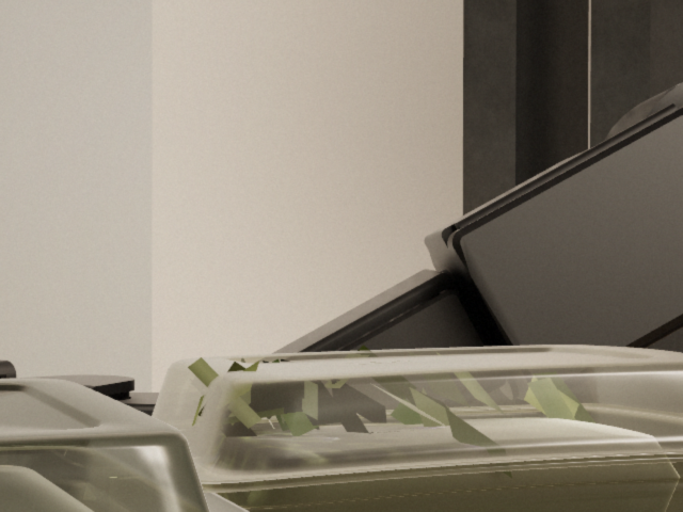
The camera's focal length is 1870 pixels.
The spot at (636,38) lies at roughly 1032 mm from the camera.
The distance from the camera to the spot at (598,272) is 790 mm.
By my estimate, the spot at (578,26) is 1134 mm from the camera.
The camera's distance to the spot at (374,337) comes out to 805 mm.
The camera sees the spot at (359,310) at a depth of 846 mm.
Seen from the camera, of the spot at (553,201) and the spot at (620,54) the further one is the spot at (620,54).
